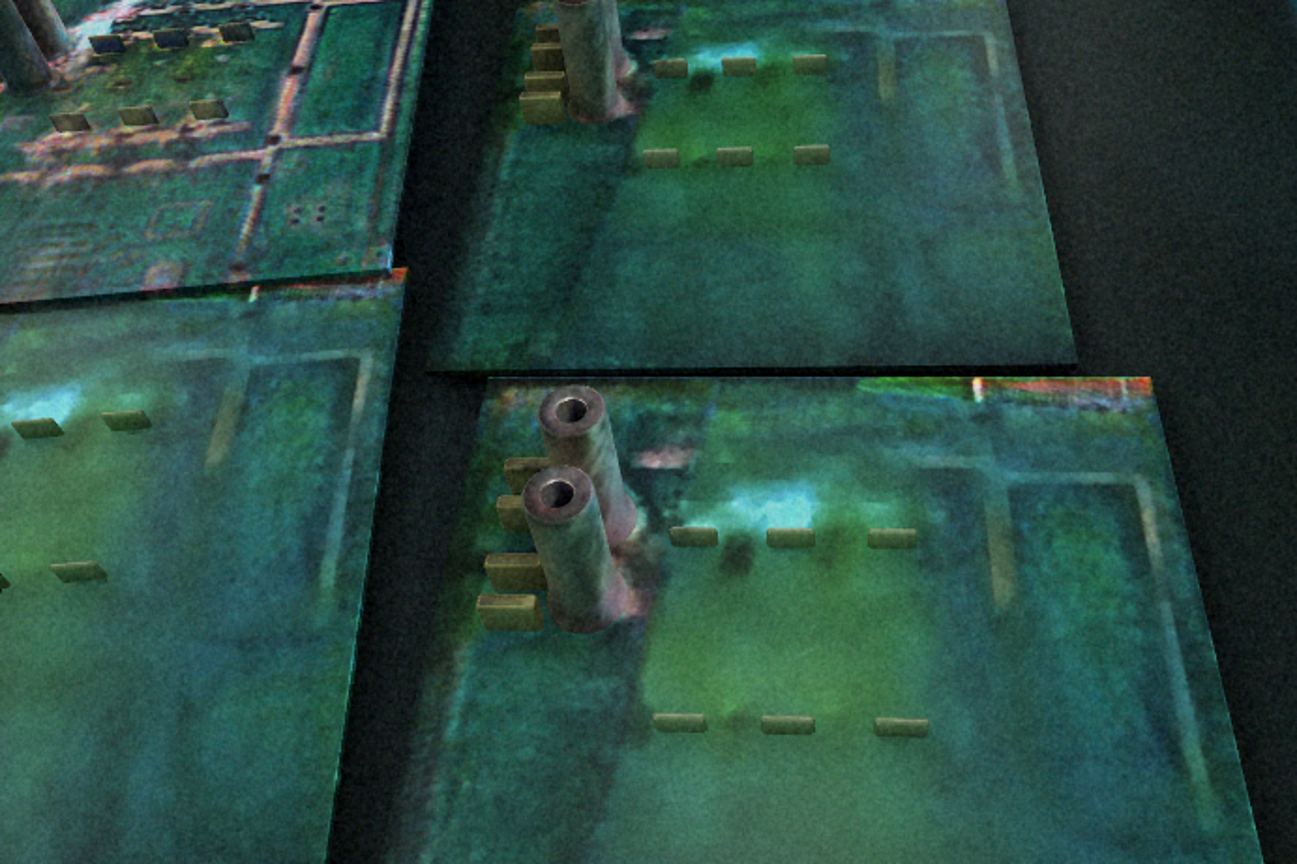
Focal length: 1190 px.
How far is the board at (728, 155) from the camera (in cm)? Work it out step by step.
Actual size ≈ 12.2 cm
Edge pixels: (480, 158), (1036, 153)
Apparent size = √((1036 - 480)² + (158 - 153)²) = 556 px
Depth = focal length × actual size / apparent size = 1190 × 12.2 / 556 = 26.1 cm
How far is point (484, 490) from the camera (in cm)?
20.9
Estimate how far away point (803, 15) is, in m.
0.29
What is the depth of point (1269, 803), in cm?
17.1
